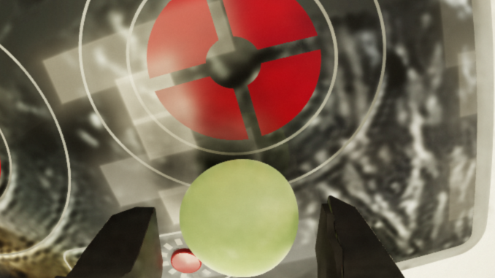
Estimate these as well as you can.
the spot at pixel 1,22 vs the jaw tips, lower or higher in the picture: higher
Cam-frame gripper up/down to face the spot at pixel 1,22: up
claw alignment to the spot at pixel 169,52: 2.0 cm left and 4.9 cm up
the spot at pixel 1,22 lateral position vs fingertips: 7.3 cm left
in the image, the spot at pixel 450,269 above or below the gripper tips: below
